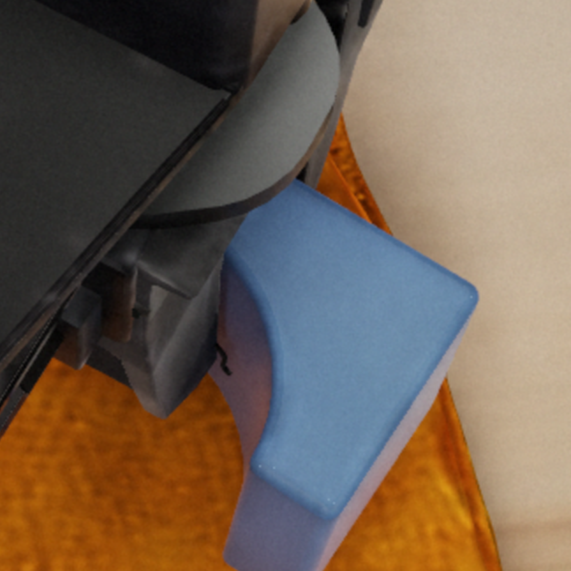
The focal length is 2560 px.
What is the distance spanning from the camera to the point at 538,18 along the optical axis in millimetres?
327

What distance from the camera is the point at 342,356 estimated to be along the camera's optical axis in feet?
0.82

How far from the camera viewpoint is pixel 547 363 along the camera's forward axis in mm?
309

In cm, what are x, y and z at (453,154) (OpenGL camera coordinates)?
(2.1, 1.6, -31.8)

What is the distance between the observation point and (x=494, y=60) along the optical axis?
12.75 inches

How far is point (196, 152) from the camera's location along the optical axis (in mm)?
215

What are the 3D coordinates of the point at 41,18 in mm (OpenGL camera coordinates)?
(-20, 22, -209)

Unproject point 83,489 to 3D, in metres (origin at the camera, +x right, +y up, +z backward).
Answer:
(-0.022, -0.023, -0.285)

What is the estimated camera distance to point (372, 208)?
308mm

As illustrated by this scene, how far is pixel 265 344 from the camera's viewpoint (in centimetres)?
25.4

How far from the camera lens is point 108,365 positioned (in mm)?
257

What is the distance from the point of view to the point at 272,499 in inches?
9.79
